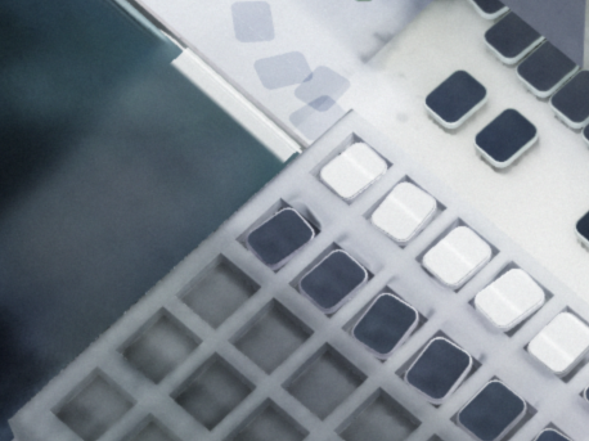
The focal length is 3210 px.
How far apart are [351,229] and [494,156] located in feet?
0.54

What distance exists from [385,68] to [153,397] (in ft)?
1.25

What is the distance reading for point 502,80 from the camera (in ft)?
8.54

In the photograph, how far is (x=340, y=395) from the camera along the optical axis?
239.5 cm

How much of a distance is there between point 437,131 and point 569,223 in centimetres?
13.4

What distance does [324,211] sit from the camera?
2.46 metres

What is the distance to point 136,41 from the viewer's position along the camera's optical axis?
262.2 cm

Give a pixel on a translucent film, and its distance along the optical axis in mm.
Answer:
[322,79], 2595 mm

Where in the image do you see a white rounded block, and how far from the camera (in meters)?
[506,313], 2.408 meters

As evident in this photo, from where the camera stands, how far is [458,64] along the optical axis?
261.2 centimetres

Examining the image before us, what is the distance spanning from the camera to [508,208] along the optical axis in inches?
100.22

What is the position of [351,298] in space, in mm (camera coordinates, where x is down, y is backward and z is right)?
(59, -2422, 43)

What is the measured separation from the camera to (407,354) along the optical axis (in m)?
2.40

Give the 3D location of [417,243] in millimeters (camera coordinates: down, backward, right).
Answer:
(18, -2441, 93)

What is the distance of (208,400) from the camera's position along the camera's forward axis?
240.0 centimetres
